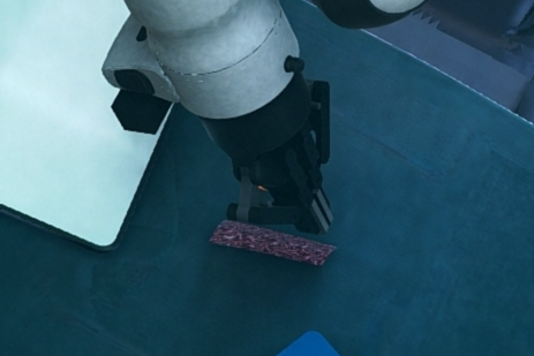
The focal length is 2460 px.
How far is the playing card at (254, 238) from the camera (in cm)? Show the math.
True size: about 8.8 cm
Opposite edges: (214, 230), (329, 254)
Apparent size = sqrt((329 - 214)^2 + (254 - 230)^2) = 117 px
Depth = focal length * true size / apparent size = 2460 * 8.8 / 117 = 185.0 cm
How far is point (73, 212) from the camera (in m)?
1.805
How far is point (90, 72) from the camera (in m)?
1.861
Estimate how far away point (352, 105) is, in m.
1.920
